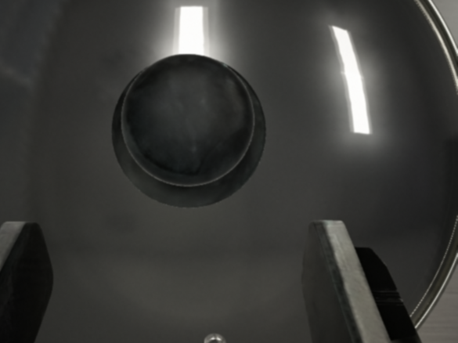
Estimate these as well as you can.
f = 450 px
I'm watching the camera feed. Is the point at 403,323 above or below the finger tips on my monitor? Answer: below
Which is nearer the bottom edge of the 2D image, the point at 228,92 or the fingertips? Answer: the fingertips
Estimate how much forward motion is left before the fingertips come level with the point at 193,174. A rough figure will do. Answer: 4 cm
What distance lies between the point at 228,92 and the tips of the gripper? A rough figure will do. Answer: 6 cm
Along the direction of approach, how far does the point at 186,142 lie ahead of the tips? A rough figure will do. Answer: 4 cm
